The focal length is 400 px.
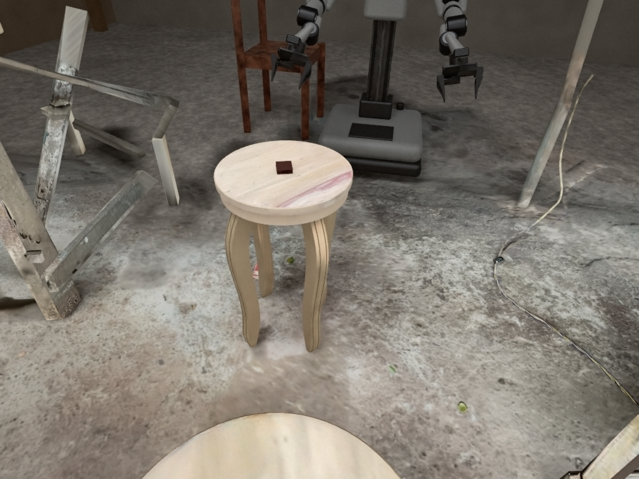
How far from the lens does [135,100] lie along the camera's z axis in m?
1.24

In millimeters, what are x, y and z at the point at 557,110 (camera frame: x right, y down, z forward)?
(873, -475, 1484)

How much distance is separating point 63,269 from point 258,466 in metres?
1.00

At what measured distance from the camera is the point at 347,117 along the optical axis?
2.00 meters

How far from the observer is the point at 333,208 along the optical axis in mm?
877

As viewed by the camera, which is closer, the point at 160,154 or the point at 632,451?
the point at 632,451

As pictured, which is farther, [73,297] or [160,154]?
[160,154]

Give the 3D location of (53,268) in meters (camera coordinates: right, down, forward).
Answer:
(-0.743, 0.081, 1.133)

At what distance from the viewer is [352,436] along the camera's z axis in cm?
47.9

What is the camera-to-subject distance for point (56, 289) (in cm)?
115.3

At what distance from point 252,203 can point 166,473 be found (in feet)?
1.65

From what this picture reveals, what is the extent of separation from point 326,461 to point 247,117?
2047 mm

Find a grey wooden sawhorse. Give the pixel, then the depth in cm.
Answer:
(29, 222), 107.6 cm

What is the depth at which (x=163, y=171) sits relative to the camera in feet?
5.25

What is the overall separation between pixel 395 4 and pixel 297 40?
59.9cm

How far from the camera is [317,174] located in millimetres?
916

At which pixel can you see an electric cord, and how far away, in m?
(495,260), 1.452 m

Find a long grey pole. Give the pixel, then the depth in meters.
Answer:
[574,69], 1.377 meters

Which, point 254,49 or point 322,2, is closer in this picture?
point 322,2

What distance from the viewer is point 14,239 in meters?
1.05

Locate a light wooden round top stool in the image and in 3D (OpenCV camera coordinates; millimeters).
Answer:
(303, 196), at (-33, -91, 845)
